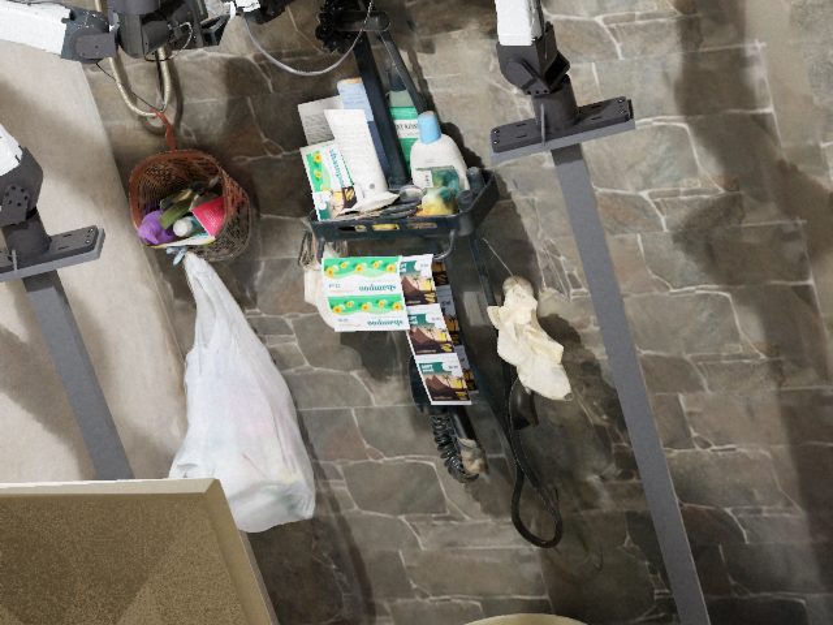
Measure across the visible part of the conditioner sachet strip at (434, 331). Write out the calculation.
Real size ~ 8.1 cm
Opposite edges: (408, 338), (458, 325)
Size in pixels = sqrt((458 - 408)**2 + (338 - 325)**2) = 52 px
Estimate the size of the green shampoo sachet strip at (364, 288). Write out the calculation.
Real size ~ 11.9 cm
Opposite edges: (364, 257), (366, 330)
Size in pixels = sqrt((366 - 364)**2 + (330 - 257)**2) = 73 px
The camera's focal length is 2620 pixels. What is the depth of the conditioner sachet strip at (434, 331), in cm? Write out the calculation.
Distance = focal length * real size / size in pixels = 2620 * 8.1 / 52 = 408.1 cm
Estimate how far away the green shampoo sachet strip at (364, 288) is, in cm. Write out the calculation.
Distance = focal length * real size / size in pixels = 2620 * 11.9 / 73 = 427.1 cm
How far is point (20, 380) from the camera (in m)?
4.117
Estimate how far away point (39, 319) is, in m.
3.877
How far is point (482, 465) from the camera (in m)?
4.334
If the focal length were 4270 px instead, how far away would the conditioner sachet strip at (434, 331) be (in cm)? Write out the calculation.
Distance = focal length * real size / size in pixels = 4270 * 8.1 / 52 = 665.1 cm
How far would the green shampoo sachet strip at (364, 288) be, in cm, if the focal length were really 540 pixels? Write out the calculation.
Distance = focal length * real size / size in pixels = 540 * 11.9 / 73 = 88.0 cm
